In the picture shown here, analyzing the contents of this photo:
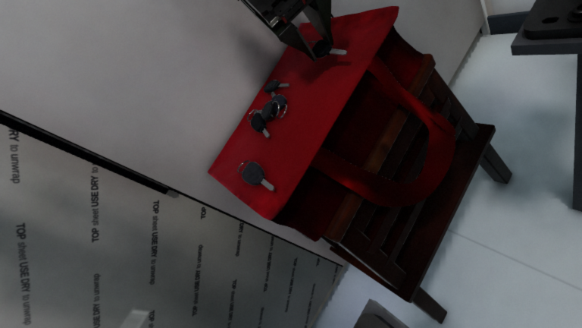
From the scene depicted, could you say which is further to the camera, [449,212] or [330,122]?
[449,212]

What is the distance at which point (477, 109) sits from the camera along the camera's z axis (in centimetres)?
84.9

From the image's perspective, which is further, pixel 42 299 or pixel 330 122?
pixel 42 299

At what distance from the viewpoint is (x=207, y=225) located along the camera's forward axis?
0.52 meters

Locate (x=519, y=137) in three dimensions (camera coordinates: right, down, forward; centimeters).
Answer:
(60.3, -6.9, 74.2)

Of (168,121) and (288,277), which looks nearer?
(168,121)

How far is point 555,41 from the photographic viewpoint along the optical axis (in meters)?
0.23

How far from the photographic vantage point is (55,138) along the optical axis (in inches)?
13.74

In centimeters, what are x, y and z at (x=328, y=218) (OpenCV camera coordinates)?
(5.0, 7.3, 37.8)

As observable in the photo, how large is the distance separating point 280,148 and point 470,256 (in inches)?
23.60

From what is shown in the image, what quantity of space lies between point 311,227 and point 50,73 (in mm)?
371

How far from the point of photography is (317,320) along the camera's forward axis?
859 mm

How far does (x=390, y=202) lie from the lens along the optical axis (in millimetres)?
383

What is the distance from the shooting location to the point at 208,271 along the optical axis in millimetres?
548

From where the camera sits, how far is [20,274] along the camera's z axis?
14.77 inches

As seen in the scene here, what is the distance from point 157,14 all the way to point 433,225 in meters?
0.57

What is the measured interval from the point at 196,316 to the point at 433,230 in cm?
49.0
